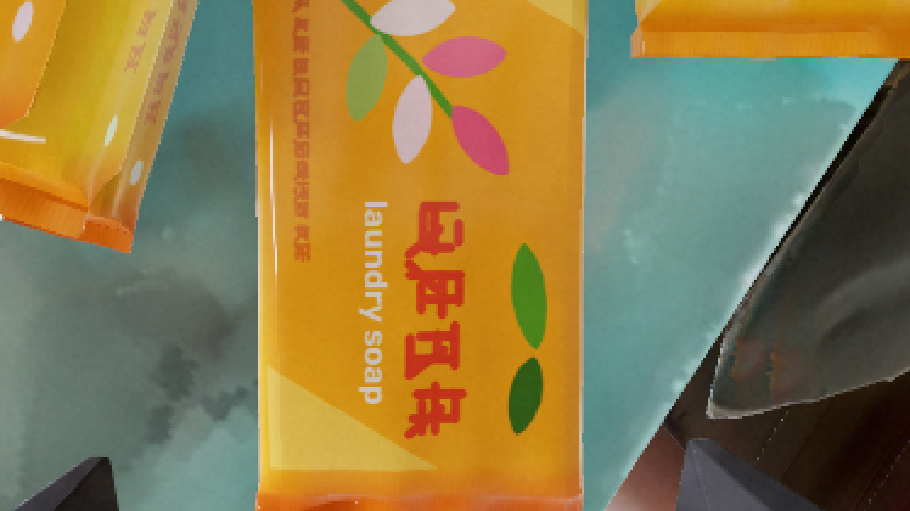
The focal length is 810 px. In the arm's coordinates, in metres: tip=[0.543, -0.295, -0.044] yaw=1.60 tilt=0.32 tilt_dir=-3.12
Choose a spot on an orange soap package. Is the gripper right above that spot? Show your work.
Orange soap package: pixel (458, 100)
Where the gripper would land: (395, 380)
Error right in the picture ~ 0.012 m
Error up in the picture ~ 0.054 m
Picture right, in the arm's axes = (cos(yaw), sin(yaw)) = (cos(1.60), sin(1.60)) = (-0.029, 1.000)
Picture up, in the arm's axes = (-sin(yaw), cos(yaw)) = (-1.000, -0.029)
Move = error right * picture right + error up * picture up = 0.012 * (-0.029, 1.000) + 0.054 * (-1.000, -0.029) = (-0.054, 0.010) m
New position = tip + move = (0.543, -0.295) + (-0.054, 0.010) = (0.489, -0.285) m
Distance to move = sqrt((-0.054)**2 + 0.010**2) = 0.055 m
Lined up (within 0.02 m)? 0.055 >= 0.02, so no
